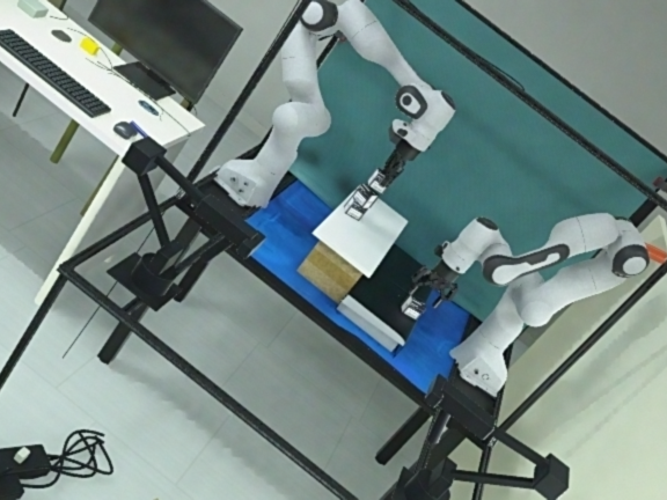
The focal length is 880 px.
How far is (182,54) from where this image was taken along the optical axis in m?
3.204

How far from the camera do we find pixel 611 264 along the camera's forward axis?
8.892 ft

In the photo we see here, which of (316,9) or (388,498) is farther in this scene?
(388,498)

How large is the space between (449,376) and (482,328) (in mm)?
206

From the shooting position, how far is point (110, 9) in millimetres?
3224

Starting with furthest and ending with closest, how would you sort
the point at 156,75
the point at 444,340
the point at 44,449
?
1. the point at 156,75
2. the point at 444,340
3. the point at 44,449

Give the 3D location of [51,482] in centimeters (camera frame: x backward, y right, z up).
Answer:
(-248.9, -80.6, -66.4)

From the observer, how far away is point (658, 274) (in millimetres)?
2359

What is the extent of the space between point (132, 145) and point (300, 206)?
1177 mm

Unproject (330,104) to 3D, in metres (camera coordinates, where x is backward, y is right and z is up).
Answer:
(-3.221, -0.011, 0.532)

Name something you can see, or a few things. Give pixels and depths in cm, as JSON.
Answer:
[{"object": "monitor", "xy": [180, 60], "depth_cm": 321.3}, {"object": "keyboard", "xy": [13, 48], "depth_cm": 279.3}]

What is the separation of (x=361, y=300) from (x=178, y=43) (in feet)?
4.001

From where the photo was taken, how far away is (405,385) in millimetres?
2675

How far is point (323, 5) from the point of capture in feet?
8.788

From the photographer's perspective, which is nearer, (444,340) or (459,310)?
(444,340)

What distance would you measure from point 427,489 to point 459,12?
1.648 m

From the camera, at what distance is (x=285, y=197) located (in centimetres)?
314.2

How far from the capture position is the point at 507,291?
2874 mm
